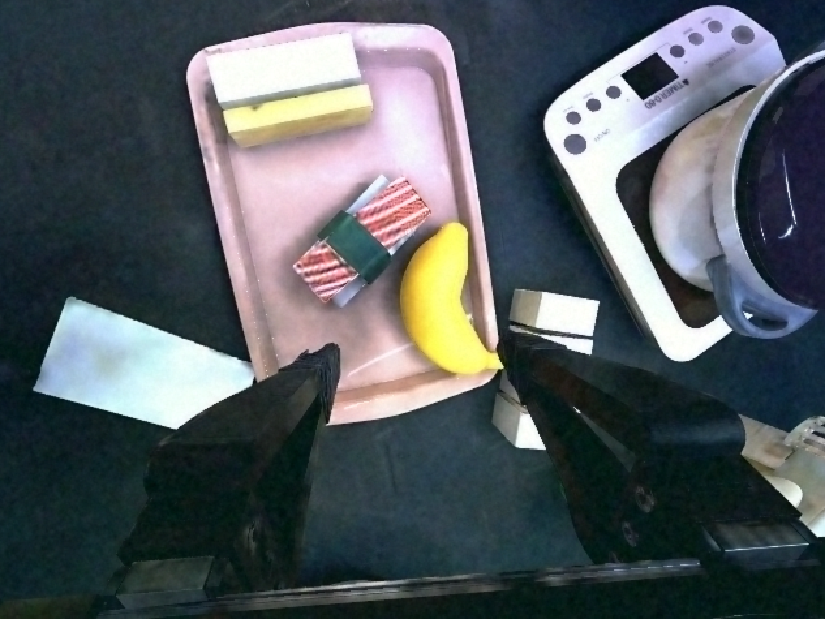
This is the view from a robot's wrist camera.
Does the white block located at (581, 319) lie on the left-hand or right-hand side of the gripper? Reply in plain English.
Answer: Easy: right.
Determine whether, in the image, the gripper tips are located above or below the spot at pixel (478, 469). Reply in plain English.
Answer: In the image, the gripper tips are above the spot at pixel (478, 469).
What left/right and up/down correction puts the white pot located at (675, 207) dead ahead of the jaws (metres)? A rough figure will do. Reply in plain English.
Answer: You'd go 0.14 m to the right and 0.04 m up.
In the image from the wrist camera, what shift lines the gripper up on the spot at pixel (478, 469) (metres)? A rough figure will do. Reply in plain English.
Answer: That's 0.05 m to the right and 0.14 m down.
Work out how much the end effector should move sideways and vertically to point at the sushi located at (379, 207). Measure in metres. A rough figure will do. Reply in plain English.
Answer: About 0.01 m to the left and 0.04 m up.
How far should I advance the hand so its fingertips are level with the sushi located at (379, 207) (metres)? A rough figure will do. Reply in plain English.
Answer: About 0.07 m.
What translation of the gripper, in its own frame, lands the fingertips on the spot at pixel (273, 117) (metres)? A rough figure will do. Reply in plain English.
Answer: 0.07 m to the left, 0.08 m up and 0.09 m forward, gripper frame.
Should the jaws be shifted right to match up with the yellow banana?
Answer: yes
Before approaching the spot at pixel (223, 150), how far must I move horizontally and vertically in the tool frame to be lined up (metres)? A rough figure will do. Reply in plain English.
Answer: Aligning the claw with the spot at pixel (223, 150) in the gripper frame takes 0.10 m to the left and 0.06 m up.
